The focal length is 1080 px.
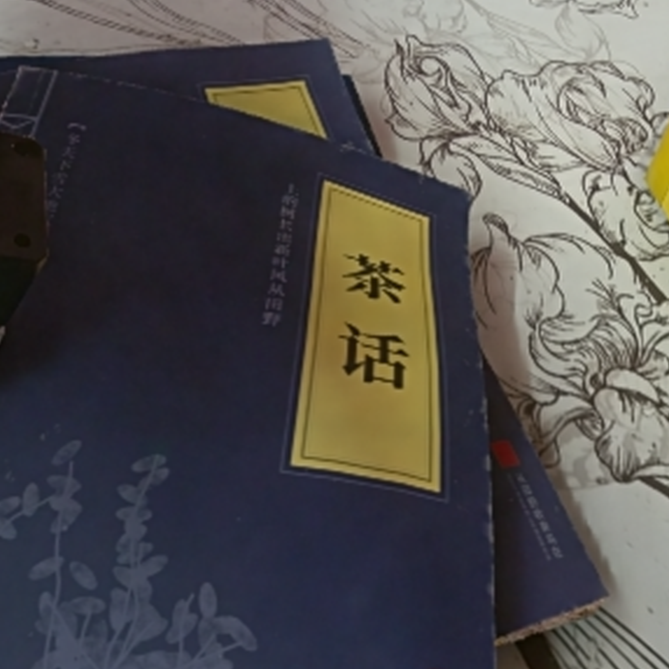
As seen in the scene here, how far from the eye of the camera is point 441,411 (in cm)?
24.7

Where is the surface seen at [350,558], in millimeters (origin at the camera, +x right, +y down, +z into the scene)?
(3, 43, 220)

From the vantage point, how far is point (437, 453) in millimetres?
239

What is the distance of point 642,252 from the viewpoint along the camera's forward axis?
0.333 meters

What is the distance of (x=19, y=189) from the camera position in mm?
201

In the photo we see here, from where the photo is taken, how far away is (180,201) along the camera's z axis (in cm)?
26.9

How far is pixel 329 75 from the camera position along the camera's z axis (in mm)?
323

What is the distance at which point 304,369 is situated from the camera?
0.243m

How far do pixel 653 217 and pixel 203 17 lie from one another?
0.557 feet

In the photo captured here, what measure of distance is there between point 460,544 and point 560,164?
165 millimetres

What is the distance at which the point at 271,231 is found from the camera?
27.1 centimetres

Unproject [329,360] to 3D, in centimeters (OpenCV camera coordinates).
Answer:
(-0.1, 0.5, 24.7)

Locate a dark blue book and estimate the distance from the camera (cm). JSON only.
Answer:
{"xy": [85, 588], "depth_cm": 21.3}
